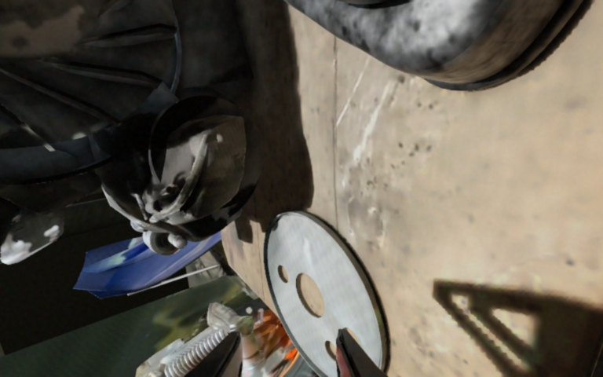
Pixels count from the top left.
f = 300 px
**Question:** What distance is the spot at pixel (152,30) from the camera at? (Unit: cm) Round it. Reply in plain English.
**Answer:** That's 21 cm.

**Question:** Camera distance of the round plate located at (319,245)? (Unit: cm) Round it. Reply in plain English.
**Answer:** The camera is 27 cm from the round plate located at (319,245).

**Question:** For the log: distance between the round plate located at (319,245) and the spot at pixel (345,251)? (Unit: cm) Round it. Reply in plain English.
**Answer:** About 4 cm, straight-line.

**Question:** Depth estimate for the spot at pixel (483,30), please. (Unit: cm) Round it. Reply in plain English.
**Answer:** Roughly 10 cm.

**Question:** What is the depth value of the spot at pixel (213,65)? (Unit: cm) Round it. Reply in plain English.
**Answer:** About 29 cm from the camera.

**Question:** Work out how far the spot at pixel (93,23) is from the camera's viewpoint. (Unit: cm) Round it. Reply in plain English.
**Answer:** Close to 19 cm.

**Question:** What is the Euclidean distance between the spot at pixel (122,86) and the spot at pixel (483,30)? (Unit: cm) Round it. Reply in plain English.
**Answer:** Estimated: 23 cm.

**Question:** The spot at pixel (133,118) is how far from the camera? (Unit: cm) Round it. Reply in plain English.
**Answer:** Around 23 cm.

